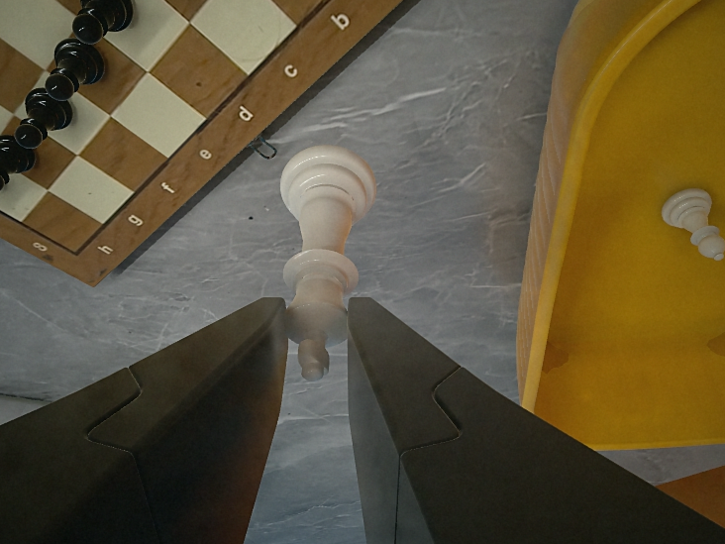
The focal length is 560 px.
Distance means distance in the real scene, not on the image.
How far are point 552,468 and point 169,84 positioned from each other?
0.20 meters

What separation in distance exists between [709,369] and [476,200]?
0.577ft

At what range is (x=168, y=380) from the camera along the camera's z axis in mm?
57

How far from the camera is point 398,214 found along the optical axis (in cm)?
26.4

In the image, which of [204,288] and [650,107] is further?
[204,288]

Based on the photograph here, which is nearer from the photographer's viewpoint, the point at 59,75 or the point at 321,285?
the point at 321,285

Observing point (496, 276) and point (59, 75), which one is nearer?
point (59, 75)

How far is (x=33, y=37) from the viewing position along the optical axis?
18.9 cm

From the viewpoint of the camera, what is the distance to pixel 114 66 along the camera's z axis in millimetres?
197

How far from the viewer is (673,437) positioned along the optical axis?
292mm

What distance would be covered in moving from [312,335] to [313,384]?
28.4 cm

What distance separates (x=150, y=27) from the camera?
18.7 centimetres

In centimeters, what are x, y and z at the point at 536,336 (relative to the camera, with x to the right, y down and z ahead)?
(7.0, 2.6, 22.6)

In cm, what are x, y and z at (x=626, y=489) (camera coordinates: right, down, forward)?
(1.8, 1.5, 3.8)

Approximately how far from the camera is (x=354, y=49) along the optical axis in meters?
0.21

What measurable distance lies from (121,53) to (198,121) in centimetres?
3.4

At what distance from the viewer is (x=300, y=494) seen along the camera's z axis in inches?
19.22

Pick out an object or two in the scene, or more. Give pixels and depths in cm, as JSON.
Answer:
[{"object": "black pawn", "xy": [53, 117], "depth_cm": 20.1}]
